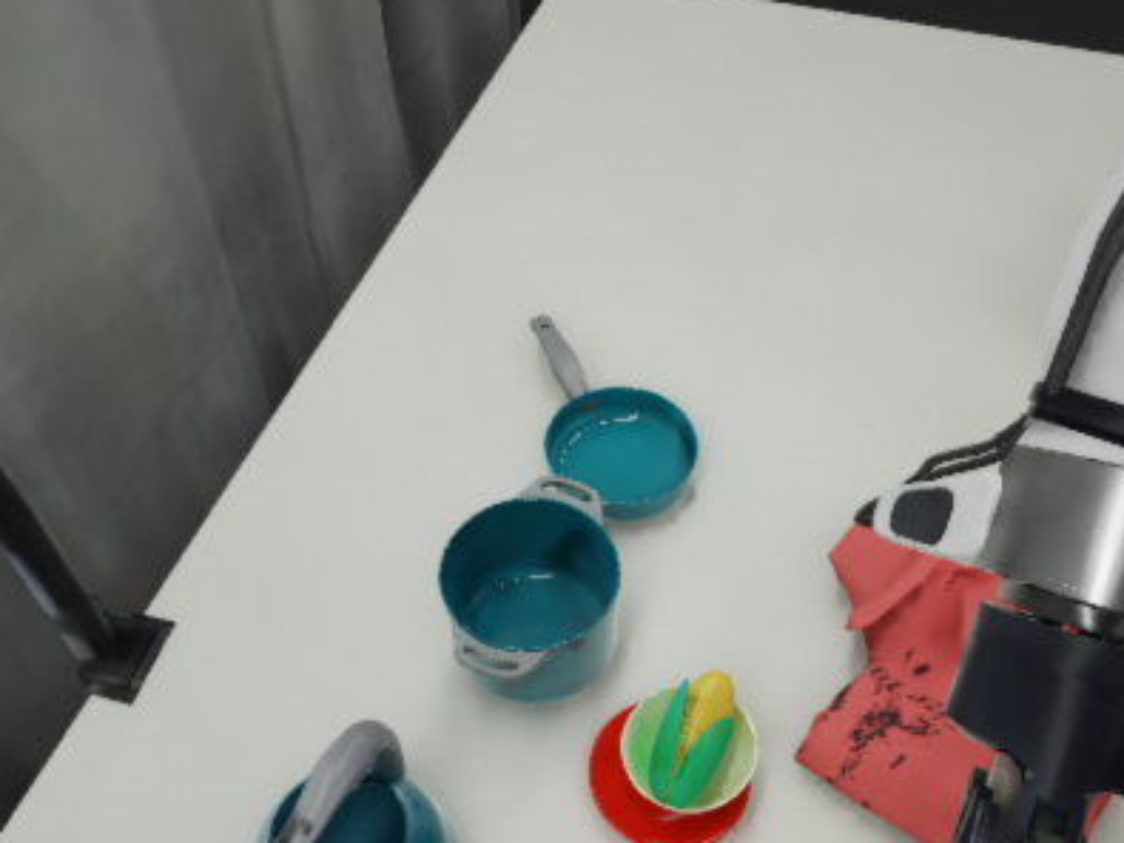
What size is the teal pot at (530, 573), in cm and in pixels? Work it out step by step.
Real span: about 13.2 cm
Endpoints: (513, 498), (555, 700)
Span in pixels = sqrt((555 - 513)^2 + (700 - 498)^2) = 206 px
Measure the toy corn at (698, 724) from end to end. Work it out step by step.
Real span: about 8.5 cm
Endpoints: (660, 802), (725, 672)
Span in pixels = sqrt((725 - 660)^2 + (802 - 672)^2) = 145 px
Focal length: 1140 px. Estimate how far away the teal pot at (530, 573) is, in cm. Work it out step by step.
Distance = focal length * real span / span in pixels = 1140 * 13.2 / 206 = 73.0 cm
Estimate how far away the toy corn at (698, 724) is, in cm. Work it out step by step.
Distance = focal length * real span / span in pixels = 1140 * 8.5 / 145 = 66.8 cm
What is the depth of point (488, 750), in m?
0.728
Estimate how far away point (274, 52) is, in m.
0.970
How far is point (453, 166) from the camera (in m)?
1.102
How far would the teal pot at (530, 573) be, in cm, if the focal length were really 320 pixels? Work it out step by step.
Distance = focal length * real span / span in pixels = 320 * 13.2 / 206 = 20.5 cm
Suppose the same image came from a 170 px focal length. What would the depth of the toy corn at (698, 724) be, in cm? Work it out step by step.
Distance = focal length * real span / span in pixels = 170 * 8.5 / 145 = 10.0 cm
